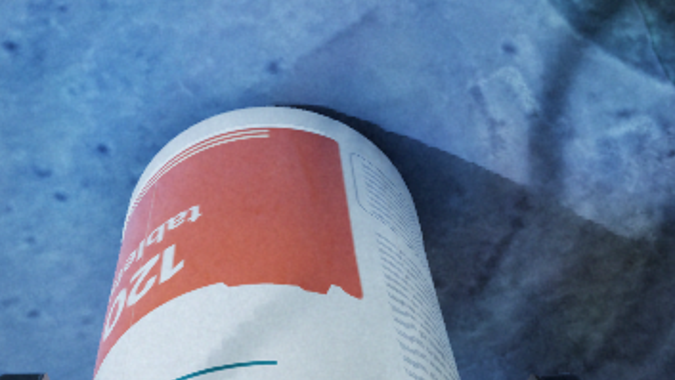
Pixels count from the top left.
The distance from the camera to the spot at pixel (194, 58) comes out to 172 mm.
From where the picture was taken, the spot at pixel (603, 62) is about 160 mm away.
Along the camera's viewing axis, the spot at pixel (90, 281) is 185 mm out.
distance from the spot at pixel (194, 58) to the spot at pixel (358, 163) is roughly 34 mm
